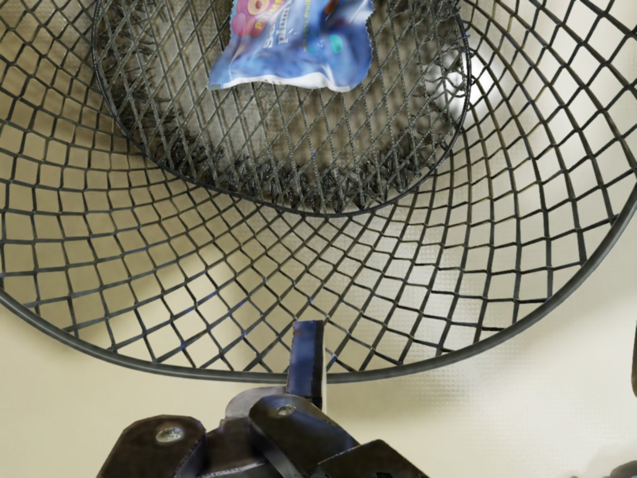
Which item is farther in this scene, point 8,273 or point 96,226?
point 96,226

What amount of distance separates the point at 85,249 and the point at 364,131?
13.2 centimetres

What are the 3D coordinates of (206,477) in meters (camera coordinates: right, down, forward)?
(-0.018, 0.038, 0.109)

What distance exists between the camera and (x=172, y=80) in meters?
0.273

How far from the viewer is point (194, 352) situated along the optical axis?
31.2 centimetres

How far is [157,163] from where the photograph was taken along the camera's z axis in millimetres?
279

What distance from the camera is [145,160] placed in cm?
27.5

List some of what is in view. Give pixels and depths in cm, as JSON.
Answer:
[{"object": "black mesh basket", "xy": [27, 315], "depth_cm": 18.5}]

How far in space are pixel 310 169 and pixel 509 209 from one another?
3.44 inches

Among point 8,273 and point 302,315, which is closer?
point 8,273

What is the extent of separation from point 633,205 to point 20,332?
26.0 centimetres

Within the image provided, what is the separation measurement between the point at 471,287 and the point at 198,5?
166 millimetres

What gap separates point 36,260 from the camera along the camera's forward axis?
0.650 ft

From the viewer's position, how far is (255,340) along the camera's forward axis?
310 millimetres

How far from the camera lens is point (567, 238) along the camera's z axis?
0.296 meters

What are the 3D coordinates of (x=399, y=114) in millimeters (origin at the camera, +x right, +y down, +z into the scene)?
(33, -51, 278)

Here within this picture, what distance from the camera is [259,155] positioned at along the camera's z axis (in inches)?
11.13

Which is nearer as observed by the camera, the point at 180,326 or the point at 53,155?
the point at 53,155
